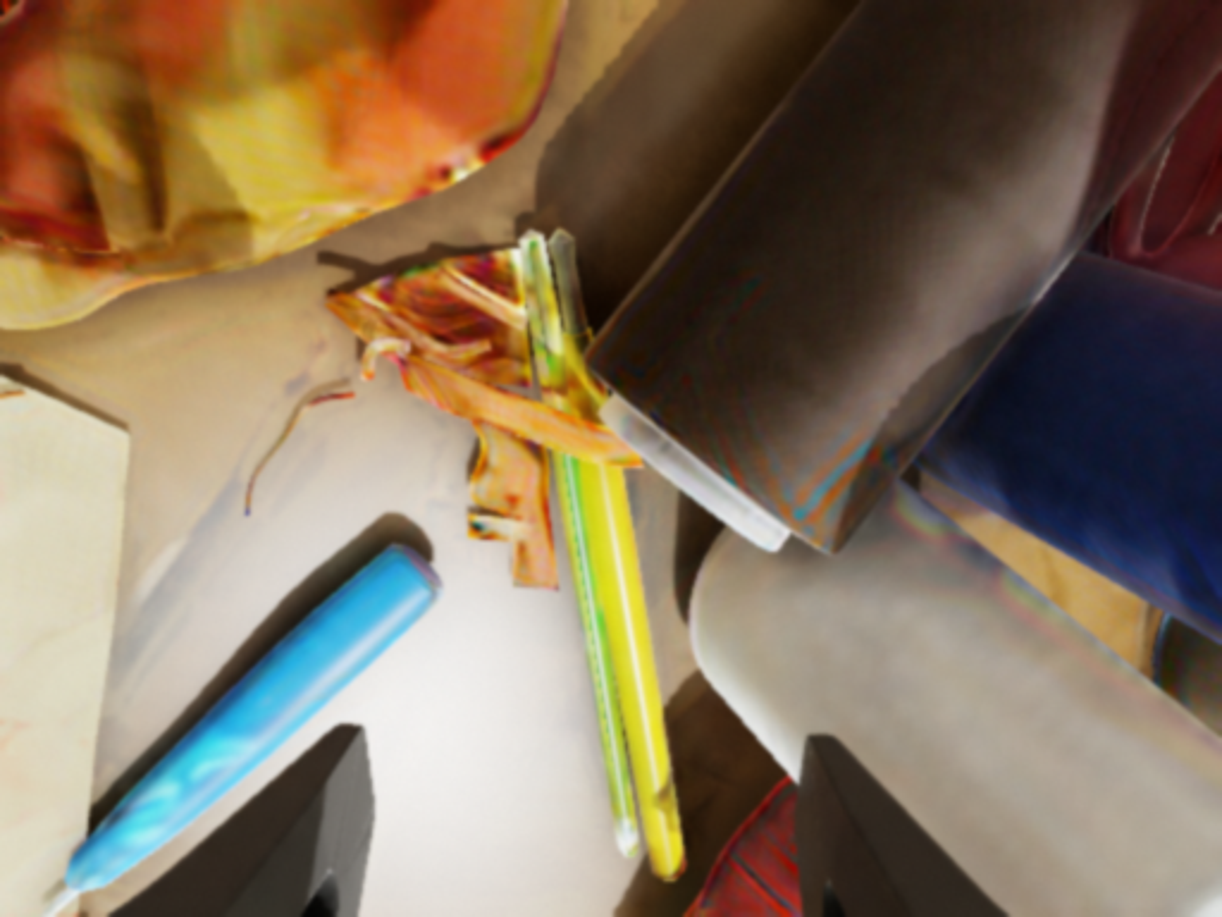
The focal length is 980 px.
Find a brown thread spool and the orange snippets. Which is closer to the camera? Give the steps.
Brown thread spool: at (1046, 127), depth ≈ 13.3 cm
Orange snippets: at (442, 337), depth ≈ 16.6 cm
Comparison: 13.3 < 16.6
Closer: brown thread spool
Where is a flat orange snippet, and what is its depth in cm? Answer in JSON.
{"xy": [507, 464], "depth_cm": 17.8}
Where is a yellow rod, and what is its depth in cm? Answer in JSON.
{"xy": [640, 741], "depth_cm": 20.7}
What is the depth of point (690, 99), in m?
0.167
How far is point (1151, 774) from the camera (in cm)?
12.2
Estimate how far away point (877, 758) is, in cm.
14.6
